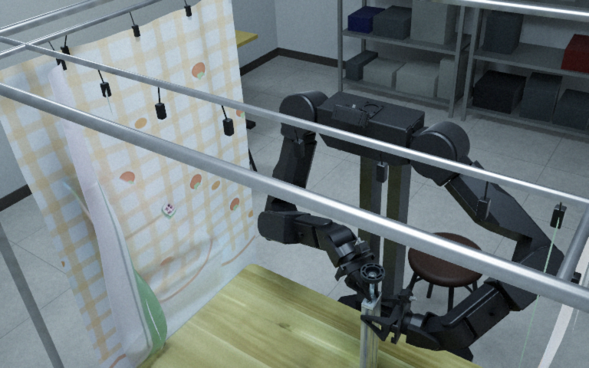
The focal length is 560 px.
- The spot at pixel (x=587, y=363) or the spot at pixel (x=531, y=296), farther from camera?
(1) the spot at pixel (x=531, y=296)
(2) the spot at pixel (x=587, y=363)
- 2
- How far is the spot at pixel (x=416, y=148) from me, looking through this camera?
(1) 0.91 m
(2) 1.36 m
- 2
- Estimate how far from the lens the spot at pixel (x=349, y=256) is.
(1) 1.40 m
(2) 2.55 m
- 1
